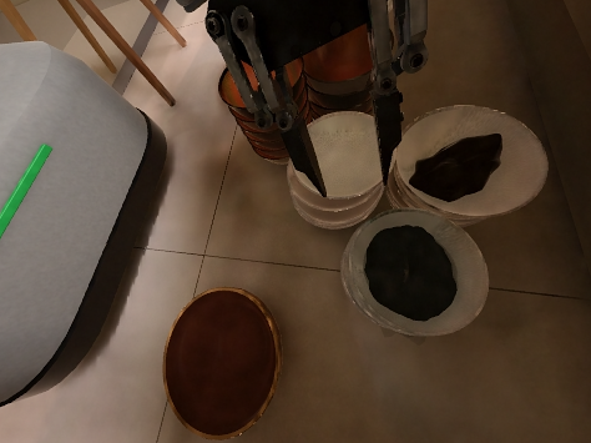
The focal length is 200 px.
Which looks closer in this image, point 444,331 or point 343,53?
point 444,331

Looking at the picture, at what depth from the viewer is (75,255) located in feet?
0.97

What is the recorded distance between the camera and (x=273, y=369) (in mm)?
258

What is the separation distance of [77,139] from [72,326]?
28.2 cm

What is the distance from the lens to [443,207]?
0.24 meters

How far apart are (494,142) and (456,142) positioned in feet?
0.10

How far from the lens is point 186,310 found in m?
0.29

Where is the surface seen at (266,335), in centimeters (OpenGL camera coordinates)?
(-4.6, -17.2, -31.2)

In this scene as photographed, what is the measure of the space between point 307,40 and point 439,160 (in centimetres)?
21.8

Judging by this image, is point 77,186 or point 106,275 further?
point 106,275

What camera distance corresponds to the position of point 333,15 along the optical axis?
0.279 feet

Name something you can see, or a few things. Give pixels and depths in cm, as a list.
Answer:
- wooden stool (105,23): 41.3 cm
- dark brown cloth (448,165): 23.1 cm
- brown bowl (237,368): 31.2 cm

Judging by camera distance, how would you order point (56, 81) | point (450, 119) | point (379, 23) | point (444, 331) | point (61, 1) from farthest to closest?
point (61, 1) > point (56, 81) > point (450, 119) > point (444, 331) > point (379, 23)

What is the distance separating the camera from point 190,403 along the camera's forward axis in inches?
10.36

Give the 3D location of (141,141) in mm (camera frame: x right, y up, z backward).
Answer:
(-301, 156, -383)

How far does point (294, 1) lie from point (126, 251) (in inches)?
17.42

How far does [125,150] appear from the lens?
1.155 feet

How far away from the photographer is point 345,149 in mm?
278
